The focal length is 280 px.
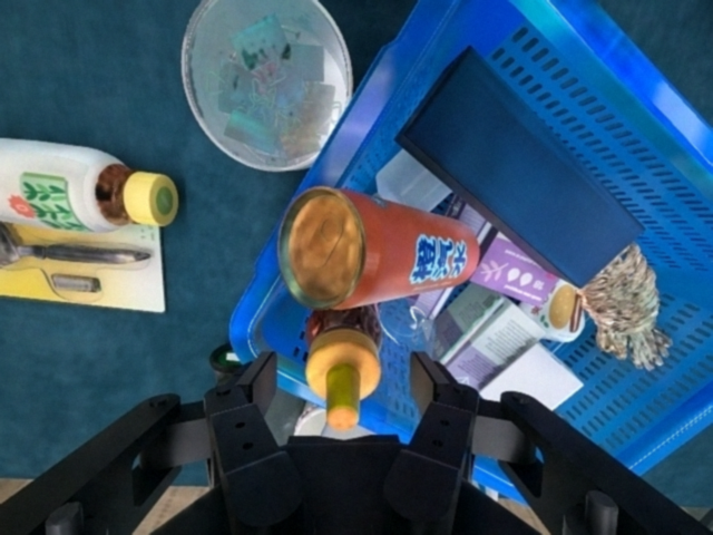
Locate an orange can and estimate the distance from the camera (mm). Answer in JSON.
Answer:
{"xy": [387, 253], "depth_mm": 117}

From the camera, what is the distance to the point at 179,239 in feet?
0.862

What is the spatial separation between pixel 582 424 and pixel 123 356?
467 millimetres

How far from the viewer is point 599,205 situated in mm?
175

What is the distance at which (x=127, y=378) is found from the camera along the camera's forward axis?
31.2cm

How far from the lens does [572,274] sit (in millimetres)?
190

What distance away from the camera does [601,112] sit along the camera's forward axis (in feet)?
0.526

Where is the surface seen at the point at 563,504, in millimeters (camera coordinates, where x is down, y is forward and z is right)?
(60, 72, 52)

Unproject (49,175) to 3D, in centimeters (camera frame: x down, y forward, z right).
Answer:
(-6.0, 18.6, -20.0)

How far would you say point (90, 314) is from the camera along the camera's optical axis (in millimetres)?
285

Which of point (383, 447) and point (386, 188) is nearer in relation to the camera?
point (383, 447)

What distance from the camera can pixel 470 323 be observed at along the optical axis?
24.8cm

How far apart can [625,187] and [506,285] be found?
0.103 metres

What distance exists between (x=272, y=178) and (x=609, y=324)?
31.9 cm

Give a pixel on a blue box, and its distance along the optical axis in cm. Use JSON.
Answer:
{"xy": [592, 224], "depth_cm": 17.9}

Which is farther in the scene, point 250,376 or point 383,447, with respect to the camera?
point 250,376

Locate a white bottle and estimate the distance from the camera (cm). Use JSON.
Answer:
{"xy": [64, 181], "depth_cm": 18.7}

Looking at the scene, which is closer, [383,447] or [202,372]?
[383,447]

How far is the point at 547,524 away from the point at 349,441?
2.27 inches

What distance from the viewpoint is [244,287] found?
0.922 ft
